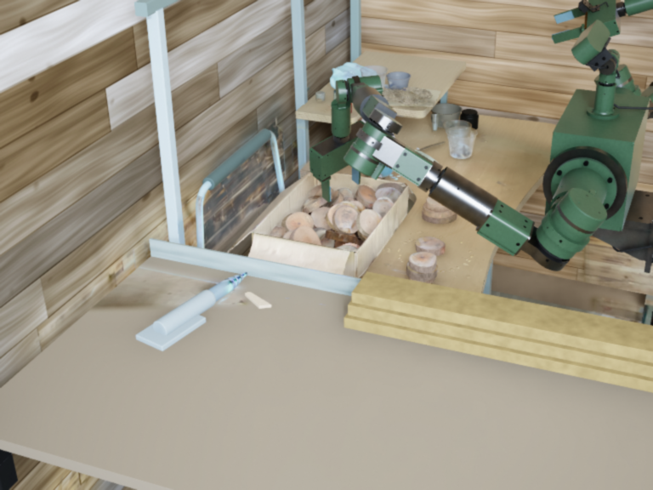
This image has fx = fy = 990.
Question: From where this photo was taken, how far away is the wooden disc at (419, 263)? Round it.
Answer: 2.2 m

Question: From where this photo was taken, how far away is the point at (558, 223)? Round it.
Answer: 1.8 m

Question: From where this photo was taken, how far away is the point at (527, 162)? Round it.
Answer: 2.8 m

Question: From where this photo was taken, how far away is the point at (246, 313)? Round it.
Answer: 1.9 m

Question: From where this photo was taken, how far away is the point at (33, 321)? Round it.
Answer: 1.9 m

